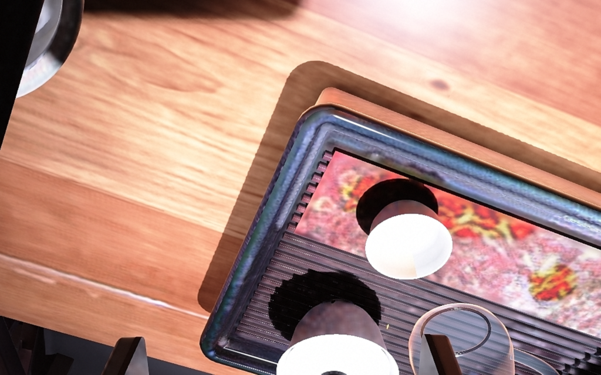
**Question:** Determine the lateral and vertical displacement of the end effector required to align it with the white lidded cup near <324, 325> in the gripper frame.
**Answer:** 22 millimetres right, 124 millimetres down.

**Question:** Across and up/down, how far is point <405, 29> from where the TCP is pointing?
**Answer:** 74 millimetres right, 77 millimetres up.

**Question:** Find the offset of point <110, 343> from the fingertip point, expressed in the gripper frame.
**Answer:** 187 millimetres left, 236 millimetres down, 325 millimetres forward.

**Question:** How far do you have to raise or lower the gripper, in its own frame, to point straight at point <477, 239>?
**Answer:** 68 millimetres down.

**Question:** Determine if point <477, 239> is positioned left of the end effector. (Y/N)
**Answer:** N.

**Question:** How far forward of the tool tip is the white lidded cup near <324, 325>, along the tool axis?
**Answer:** Approximately 191 millimetres.

